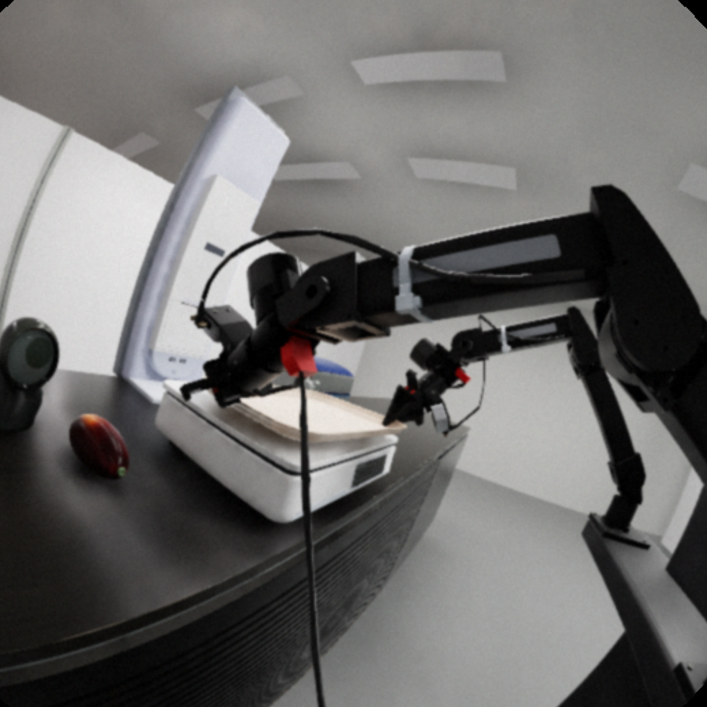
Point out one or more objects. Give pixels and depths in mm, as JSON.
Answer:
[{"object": "barcode scanner", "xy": [17, 402], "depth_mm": 280}, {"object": "scale", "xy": [264, 493], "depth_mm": 362}, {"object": "beige tray", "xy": [326, 428], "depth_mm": 487}, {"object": "dark red mango", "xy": [109, 443], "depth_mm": 307}]

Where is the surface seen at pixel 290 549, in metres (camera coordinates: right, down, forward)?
(-0.074, 0.234, 0.348)

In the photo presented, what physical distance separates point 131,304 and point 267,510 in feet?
2.122

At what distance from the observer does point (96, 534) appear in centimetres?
22.0

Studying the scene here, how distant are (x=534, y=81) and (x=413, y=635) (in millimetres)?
2848

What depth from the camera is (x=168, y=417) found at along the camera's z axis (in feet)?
1.522

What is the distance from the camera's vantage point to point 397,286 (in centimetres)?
24.3

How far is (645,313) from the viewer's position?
132 mm

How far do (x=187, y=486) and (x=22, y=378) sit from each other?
27.6 centimetres

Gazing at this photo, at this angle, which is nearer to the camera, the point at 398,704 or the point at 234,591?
the point at 234,591

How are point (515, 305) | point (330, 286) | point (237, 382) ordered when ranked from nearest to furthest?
point (515, 305), point (330, 286), point (237, 382)

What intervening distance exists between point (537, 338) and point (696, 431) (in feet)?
1.667

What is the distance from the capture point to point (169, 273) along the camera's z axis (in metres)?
0.716

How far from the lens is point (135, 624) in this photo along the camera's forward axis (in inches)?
6.22

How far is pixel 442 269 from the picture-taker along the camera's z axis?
225 mm

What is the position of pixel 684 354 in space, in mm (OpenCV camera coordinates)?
(175, 0, 116)

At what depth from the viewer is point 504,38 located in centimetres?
100.1

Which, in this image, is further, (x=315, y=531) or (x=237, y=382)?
(x=315, y=531)
